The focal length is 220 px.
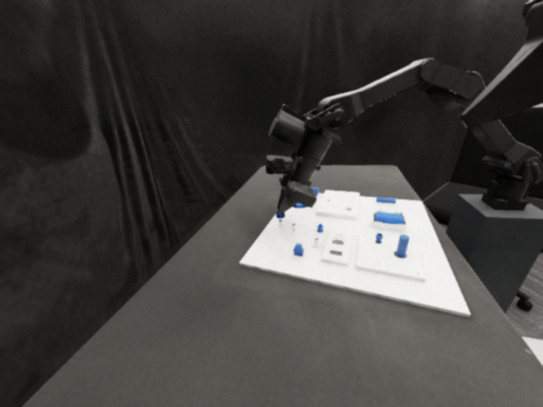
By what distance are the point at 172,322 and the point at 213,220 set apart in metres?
0.326

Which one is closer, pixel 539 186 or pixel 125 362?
pixel 125 362

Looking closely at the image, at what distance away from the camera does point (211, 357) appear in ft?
0.985

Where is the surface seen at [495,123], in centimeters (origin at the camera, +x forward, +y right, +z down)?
(47.2, 48.1, -17.2)

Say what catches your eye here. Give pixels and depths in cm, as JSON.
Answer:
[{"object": "white task board", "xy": [425, 276], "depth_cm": 37.4}]

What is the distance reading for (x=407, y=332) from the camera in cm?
30.8

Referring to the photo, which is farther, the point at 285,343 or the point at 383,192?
the point at 383,192

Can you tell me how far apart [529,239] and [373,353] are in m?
0.581

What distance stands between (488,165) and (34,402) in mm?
962

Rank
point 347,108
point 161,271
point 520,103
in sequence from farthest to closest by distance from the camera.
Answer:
point 161,271 > point 347,108 > point 520,103

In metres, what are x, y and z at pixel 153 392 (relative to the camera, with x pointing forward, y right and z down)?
(0.269, -0.144, 0.231)

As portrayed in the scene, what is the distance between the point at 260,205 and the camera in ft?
2.313

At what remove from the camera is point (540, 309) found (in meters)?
1.088

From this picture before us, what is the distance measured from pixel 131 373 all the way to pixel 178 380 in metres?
0.067

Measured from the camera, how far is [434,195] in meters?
1.257

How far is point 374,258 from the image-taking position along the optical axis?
0.425 metres

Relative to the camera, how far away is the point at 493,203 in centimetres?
57.8

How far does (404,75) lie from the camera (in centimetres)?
41.9
